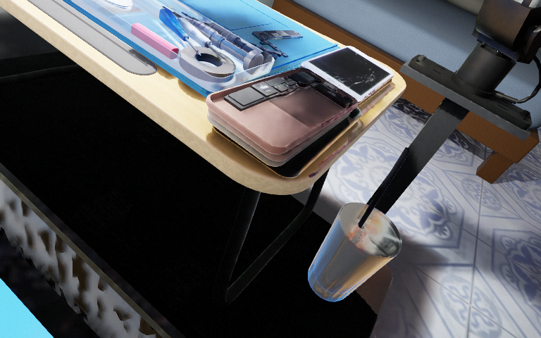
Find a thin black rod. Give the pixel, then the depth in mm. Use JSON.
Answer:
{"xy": [378, 196], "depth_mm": 419}

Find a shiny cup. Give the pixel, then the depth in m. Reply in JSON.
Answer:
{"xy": [355, 248], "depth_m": 0.417}

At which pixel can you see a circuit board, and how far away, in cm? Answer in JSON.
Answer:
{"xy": [261, 34], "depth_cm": 42.7}

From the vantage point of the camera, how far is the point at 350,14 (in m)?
1.412

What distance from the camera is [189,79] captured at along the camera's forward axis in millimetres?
286

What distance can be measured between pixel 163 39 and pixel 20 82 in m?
0.502

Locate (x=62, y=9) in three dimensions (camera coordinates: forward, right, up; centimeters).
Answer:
(31.5, -19.0, 14.6)

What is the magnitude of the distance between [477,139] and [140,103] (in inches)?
54.79

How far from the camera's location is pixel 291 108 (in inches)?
10.47

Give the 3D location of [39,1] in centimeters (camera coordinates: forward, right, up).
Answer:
(31.2, -20.9, 15.2)

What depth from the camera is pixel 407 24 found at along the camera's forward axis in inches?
52.39

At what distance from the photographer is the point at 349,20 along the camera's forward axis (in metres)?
1.425

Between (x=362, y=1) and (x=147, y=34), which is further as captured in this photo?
(x=362, y=1)

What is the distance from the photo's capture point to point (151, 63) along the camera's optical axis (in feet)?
0.960

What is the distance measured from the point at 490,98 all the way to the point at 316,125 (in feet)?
1.385

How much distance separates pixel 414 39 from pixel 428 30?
0.235 feet

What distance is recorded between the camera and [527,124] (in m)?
0.503

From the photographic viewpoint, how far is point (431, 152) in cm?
60.4

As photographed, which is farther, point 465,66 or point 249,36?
point 465,66
